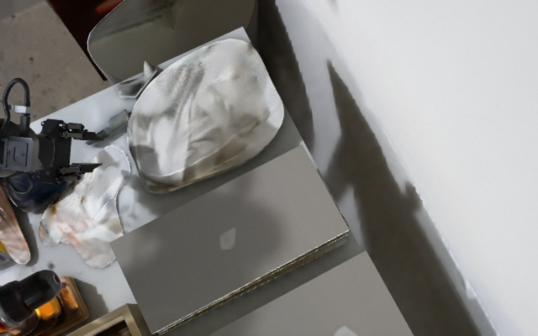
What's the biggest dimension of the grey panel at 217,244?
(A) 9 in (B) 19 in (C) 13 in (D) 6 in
C
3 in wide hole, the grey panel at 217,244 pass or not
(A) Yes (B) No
B
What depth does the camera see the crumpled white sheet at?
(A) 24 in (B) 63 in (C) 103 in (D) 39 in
D
